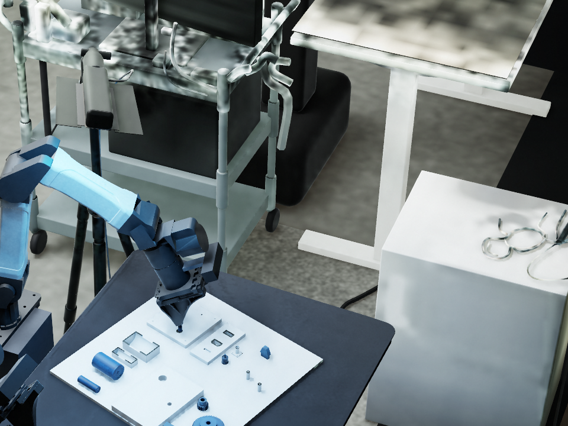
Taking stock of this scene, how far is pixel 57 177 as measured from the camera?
2746mm

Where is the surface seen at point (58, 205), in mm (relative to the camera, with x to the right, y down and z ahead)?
(-663, -24, 4339)

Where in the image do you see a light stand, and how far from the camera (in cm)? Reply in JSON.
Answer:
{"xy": [91, 105], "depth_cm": 242.0}

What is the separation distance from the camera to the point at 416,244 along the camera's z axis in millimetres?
3554

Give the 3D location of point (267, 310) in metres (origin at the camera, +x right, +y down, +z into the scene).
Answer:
(-0.035, 0.203, 3.082)

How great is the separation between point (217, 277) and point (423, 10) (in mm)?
1501

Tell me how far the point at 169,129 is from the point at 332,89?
35.52 inches

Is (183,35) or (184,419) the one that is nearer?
(184,419)

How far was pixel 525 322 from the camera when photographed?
11.510 feet

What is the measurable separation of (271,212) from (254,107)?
1.406 ft

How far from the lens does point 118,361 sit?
293.2 cm

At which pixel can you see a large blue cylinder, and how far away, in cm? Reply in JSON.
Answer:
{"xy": [100, 362], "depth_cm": 288.5}

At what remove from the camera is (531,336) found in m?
3.525

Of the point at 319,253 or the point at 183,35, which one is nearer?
the point at 183,35

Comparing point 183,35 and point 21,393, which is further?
point 183,35

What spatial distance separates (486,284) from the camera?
3.484 metres

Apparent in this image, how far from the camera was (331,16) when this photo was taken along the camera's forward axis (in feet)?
13.230

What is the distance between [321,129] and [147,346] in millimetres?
1757

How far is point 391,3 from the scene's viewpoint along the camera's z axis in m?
4.099
